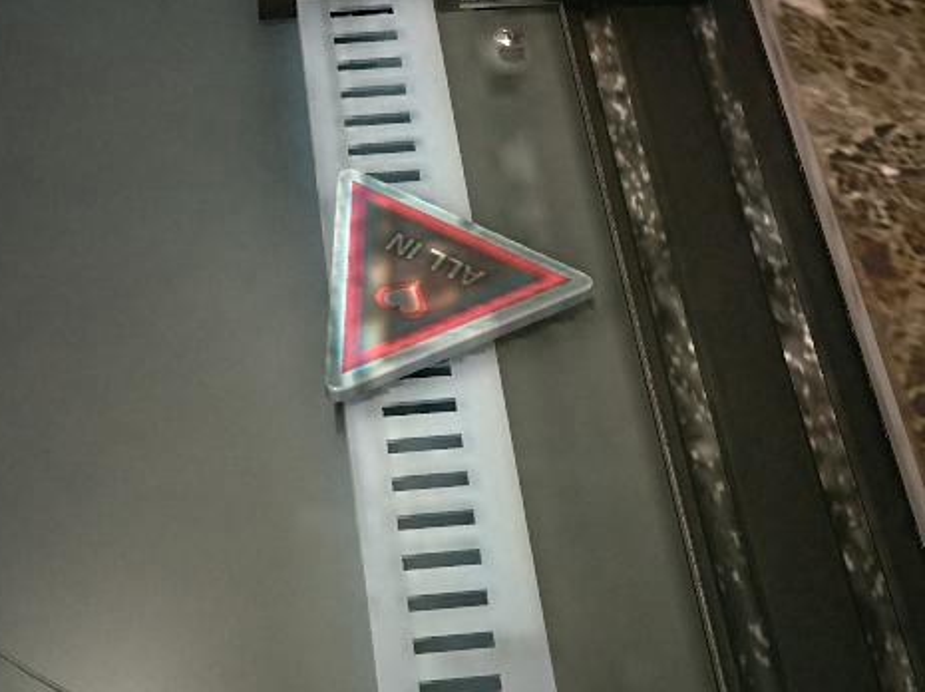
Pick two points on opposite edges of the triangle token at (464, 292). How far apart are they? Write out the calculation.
Actual size ~ 6.3 cm
Endpoints: (330, 284), (584, 301)
Size in pixels = sqrt((584 - 330)**2 + (301 - 284)**2) = 255 px
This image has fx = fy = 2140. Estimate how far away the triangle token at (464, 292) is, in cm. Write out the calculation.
Depth = focal length * actual size / size in pixels = 2140 * 6.3 / 255 = 52.9 cm
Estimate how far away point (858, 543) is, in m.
0.495
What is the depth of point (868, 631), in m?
0.479
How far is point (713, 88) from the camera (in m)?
0.594
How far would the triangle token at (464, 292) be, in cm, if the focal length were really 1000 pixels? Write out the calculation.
Depth = focal length * actual size / size in pixels = 1000 * 6.3 / 255 = 24.7 cm
